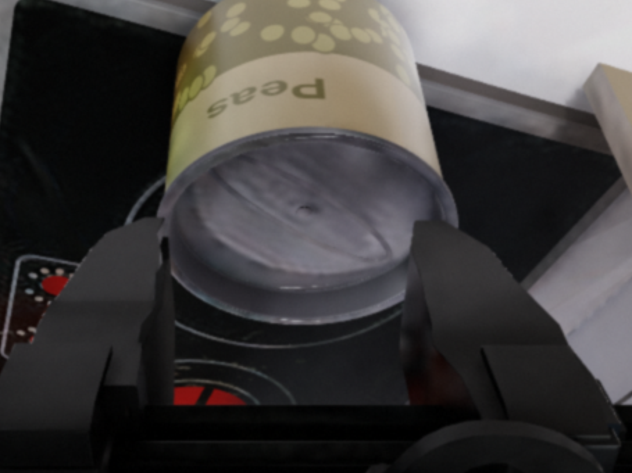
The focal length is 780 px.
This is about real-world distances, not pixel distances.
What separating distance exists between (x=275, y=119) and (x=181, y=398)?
0.21 m

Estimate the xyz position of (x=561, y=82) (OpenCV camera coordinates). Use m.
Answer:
(0.068, -0.043, 0.220)

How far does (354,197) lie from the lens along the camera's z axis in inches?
6.75

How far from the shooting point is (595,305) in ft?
1.00

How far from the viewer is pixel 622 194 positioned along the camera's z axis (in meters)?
0.26

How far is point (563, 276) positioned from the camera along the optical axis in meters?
0.29

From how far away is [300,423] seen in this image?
0.335ft

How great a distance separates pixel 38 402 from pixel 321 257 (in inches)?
4.11

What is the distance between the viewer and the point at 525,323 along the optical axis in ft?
0.36

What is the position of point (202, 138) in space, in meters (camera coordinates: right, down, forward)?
(-0.023, -0.020, 0.156)

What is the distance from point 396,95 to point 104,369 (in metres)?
0.09

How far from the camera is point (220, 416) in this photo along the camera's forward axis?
10.2cm

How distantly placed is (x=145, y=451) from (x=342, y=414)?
0.085 feet

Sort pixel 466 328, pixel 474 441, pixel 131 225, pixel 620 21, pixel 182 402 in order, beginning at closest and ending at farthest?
pixel 474 441
pixel 466 328
pixel 131 225
pixel 620 21
pixel 182 402

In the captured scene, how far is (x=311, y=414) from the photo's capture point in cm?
10.3

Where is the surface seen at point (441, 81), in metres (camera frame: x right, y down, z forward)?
(0.033, -0.042, 0.211)

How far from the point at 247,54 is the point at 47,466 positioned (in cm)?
10.1

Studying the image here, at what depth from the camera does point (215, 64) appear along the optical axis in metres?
0.17

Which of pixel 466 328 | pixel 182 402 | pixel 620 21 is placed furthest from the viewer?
pixel 182 402

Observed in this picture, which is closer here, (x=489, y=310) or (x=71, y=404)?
(x=71, y=404)

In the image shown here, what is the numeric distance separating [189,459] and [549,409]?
0.141ft

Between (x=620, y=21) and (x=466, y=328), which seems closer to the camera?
(x=466, y=328)

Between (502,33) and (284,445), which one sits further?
(502,33)
